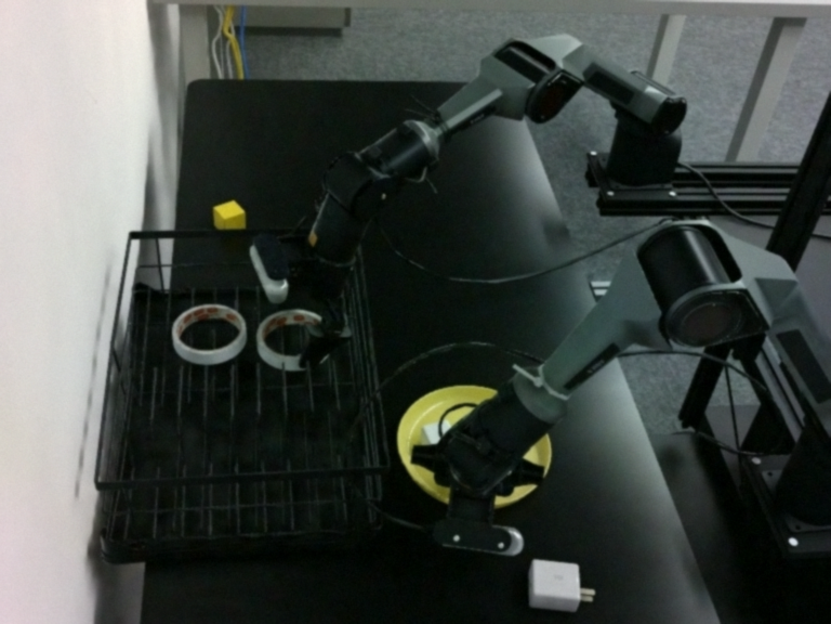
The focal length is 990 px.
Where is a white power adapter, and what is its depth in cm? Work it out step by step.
Pixel: (564, 594)
Endpoints: (529, 582), (594, 590)
Size in the image = √((594 - 529)² + (590 - 582)²) = 65 px
Physical size ≈ 6.9 cm
Depth = focal length × physical size / size in the image = 990 × 6.9 / 65 = 105.1 cm
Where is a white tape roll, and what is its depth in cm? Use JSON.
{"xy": [299, 315], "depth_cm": 125.1}
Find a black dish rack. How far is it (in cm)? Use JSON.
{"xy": [202, 441], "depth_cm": 115.8}
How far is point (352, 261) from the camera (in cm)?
115.5
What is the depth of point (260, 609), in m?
1.01
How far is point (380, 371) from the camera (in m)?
1.28
